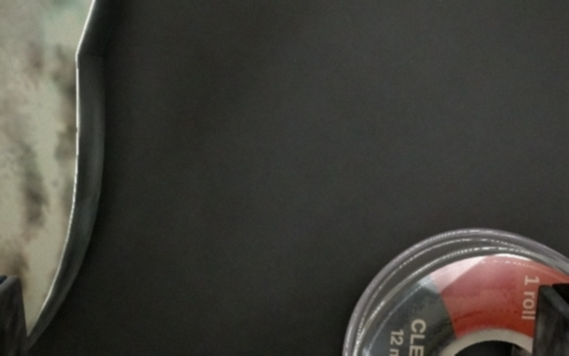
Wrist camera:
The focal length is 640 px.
the surface at 67,344 observed depth (inches): 6.4
direct distance the surface at 0,173–the surface at 468,349 (inches): 4.6
nearer item, the surface at 163,355 vs the surface at 0,173: surface at 0,173
line length the surface at 456,185 to the surface at 163,355 (inches): 3.3
camera range to the surface at 456,185 (inches): 6.0
the surface at 468,349 depth (from camera) (inches): 6.3
depth reading for the surface at 343,106 (inches): 6.0
camera depth of the surface at 276,42 (inches): 5.9
